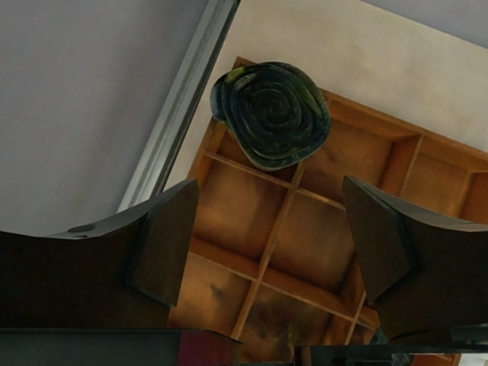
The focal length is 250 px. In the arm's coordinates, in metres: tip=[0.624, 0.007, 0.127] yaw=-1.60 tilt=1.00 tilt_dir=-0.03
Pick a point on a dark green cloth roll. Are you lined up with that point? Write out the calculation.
Dark green cloth roll: pixel (267, 116)
Going straight down, the gripper lands at: (268, 177)
Error right in the image ≈ 0.000 m
Error up in the image ≈ 0.044 m
Image right, in the arm's axes = (cos(yaw), sin(yaw)) = (cos(-1.60), sin(-1.60)) = (-0.029, -1.000)
Image up, in the arm's axes = (-sin(yaw), cos(yaw)) = (1.000, -0.029)
Move = error right * image right + error up * image up = 0.000 * (-0.029, -1.000) + 0.044 * (1.000, -0.029) = (0.044, -0.001) m
Target = tip + move = (0.624, 0.007) + (0.044, -0.001) = (0.668, 0.006) m
Length of the move = sqrt(0.044^2 + (-0.001)^2) = 0.044 m
Lined up (within 0.02 m)? 0.044 >= 0.02, so no
